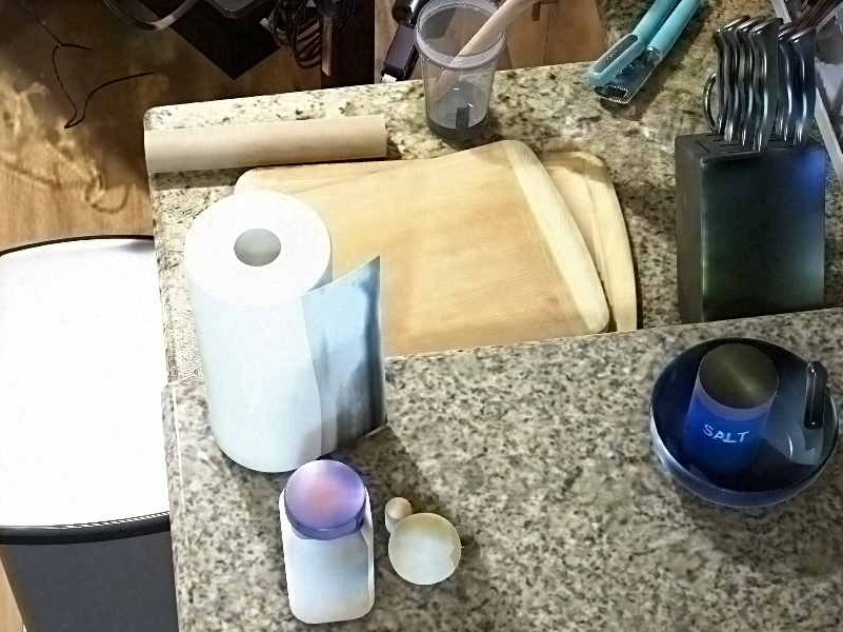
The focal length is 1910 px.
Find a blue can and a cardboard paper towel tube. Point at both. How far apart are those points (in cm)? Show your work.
Blue can: at (725, 418), depth ≈ 176.4 cm
Cardboard paper towel tube: at (205, 141), depth ≈ 219.1 cm
Gap across the image ≈ 59.3 cm
Depth gap = 219.1 − 176.4 = 42.7 cm
Straight-line distance = √(gap across the image² + depth gap²) = √(59.3² + 42.7²) = 73.1 cm
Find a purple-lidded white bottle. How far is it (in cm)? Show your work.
Pixel: (338, 498)
Edge pixels: (283, 545), (373, 536)
Span in the image = √((373 − 283)² + (545 − 536)²) = 90 px
Physical span ≈ 8.0 cm
Distance = focal length × physical span ÷ span in the image = 1910 × 8.0 ÷ 90 = 169.8 cm
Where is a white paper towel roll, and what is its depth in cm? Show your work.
Pixel: (313, 396)
Edge pixels: (198, 341), (380, 315)
Span in the image = √((380 − 198)² + (341 − 315)²) = 184 px
Physical span ≈ 16.8 cm
Distance = focal length × physical span ÷ span in the image = 1910 × 16.8 ÷ 184 = 174.4 cm
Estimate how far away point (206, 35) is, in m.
3.301
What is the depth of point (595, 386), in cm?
191.4
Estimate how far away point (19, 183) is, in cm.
332.5
